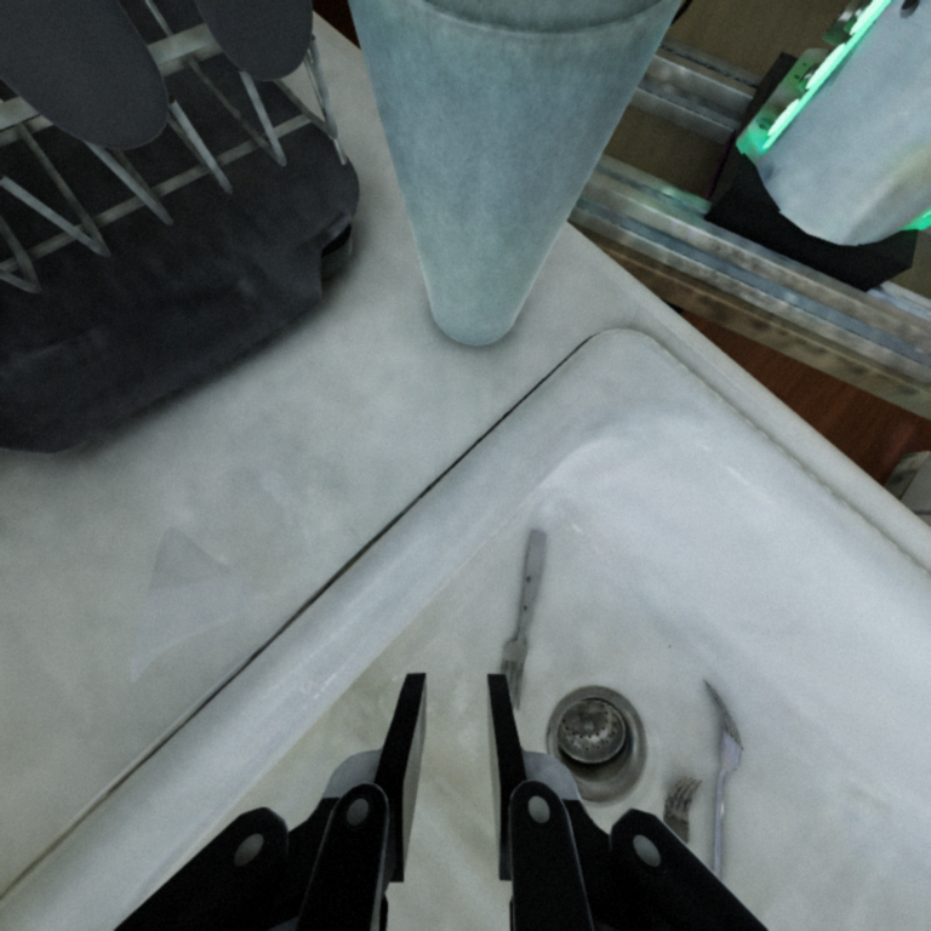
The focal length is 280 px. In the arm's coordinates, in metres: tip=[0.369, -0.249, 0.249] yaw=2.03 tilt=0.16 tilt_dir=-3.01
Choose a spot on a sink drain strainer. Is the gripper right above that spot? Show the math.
Sink drain strainer: pixel (597, 731)
Spot straight below the gripper: (452, 577)
Error right in the picture ~ 0.182 m
Error up in the picture ~ -0.198 m
Picture right, in the arm's axes = (cos(yaw), sin(yaw)) = (cos(2.03), sin(2.03)) = (-0.443, 0.896)
Picture up, in the arm's axes = (-sin(yaw), cos(yaw)) = (-0.896, -0.443)
Move = error right * picture right + error up * picture up = 0.182 * (-0.443, 0.896) + (-0.198) * (-0.896, -0.443) = (0.097, 0.251) m
Target = tip + move = (0.369, -0.249) + (0.097, 0.251) = (0.466, 0.002) m
Distance to move = sqrt(0.097**2 + 0.251**2) = 0.269 m
Lined up (within 0.02 m)? 0.269 >= 0.02, so no
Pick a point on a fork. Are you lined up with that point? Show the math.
Fork: pixel (679, 826)
Spot straight below the gripper: (452, 577)
Error right in the picture ~ 0.244 m
Error up in the picture ~ -0.259 m
Picture right, in the arm's axes = (cos(yaw), sin(yaw)) = (cos(2.03), sin(2.03)) = (-0.443, 0.896)
Picture up, in the arm's axes = (-sin(yaw), cos(yaw)) = (-0.896, -0.443)
Move = error right * picture right + error up * picture up = 0.244 * (-0.443, 0.896) + (-0.259) * (-0.896, -0.443) = (0.124, 0.333) m
Target = tip + move = (0.369, -0.249) + (0.124, 0.333) = (0.493, 0.084) m
Distance to move = sqrt(0.124**2 + 0.333**2) = 0.355 m
Lined up (within 0.02 m)? 0.355 >= 0.02, so no
